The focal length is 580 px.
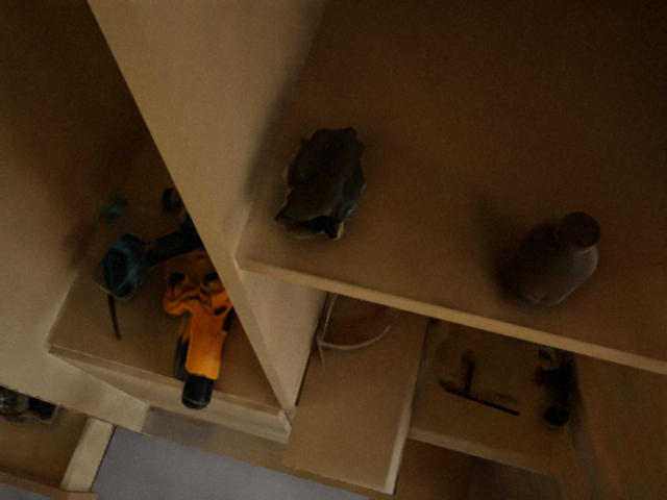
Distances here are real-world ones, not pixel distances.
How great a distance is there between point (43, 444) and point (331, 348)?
2.814ft

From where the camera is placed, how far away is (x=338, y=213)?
28.0 cm

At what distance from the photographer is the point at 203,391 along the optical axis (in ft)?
2.561

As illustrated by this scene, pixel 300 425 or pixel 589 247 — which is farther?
pixel 300 425

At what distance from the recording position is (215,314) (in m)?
0.811

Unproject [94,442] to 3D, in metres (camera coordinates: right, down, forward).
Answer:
(-0.511, 0.411, 1.230)

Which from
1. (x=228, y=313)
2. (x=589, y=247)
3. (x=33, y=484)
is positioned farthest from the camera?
(x=33, y=484)

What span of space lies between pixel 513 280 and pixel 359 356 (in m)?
0.561

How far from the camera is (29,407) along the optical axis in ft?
4.050

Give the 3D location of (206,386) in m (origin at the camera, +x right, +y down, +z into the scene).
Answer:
(-0.173, 0.187, 0.785)

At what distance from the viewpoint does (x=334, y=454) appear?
77.3 centimetres

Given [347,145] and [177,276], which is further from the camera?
[177,276]

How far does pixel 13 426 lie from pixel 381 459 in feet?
3.203

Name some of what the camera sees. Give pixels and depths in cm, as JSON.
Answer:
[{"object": "cordless drill", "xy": [129, 261], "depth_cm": 83.9}, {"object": "jar", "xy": [554, 245], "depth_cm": 25.5}]

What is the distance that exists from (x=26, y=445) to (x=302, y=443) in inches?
33.55

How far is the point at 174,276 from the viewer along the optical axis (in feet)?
2.756

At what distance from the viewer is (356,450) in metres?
0.773

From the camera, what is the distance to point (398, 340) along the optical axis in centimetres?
83.5
